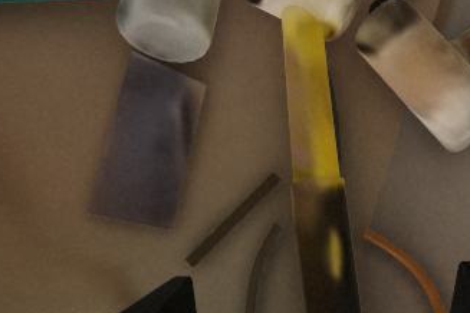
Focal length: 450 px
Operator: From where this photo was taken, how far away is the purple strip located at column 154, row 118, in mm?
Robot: The camera is 251 mm from the purple strip located at column 154, row 118.
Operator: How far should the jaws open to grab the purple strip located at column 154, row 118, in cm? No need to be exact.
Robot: I'd estimate 5 cm.
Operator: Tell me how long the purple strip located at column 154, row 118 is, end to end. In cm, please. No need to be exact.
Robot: close to 9 cm
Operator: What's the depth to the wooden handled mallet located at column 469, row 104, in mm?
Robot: The camera is 223 mm from the wooden handled mallet located at column 469, row 104.
